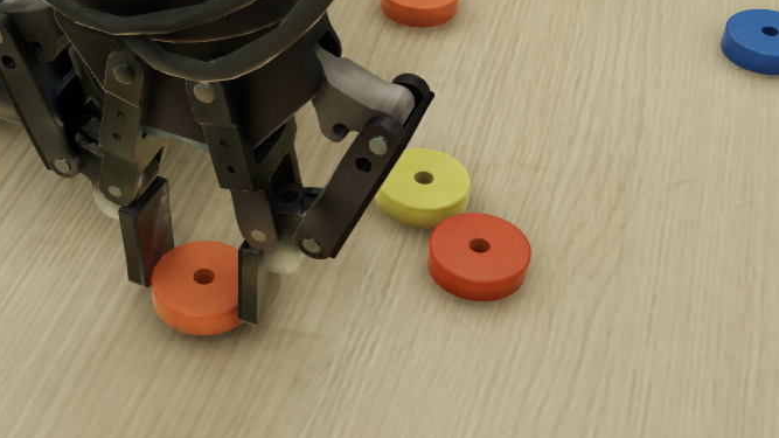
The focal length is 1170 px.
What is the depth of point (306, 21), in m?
0.229
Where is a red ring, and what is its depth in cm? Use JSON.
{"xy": [460, 243], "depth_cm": 42.0}
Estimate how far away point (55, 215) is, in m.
0.450
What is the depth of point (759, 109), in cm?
48.9
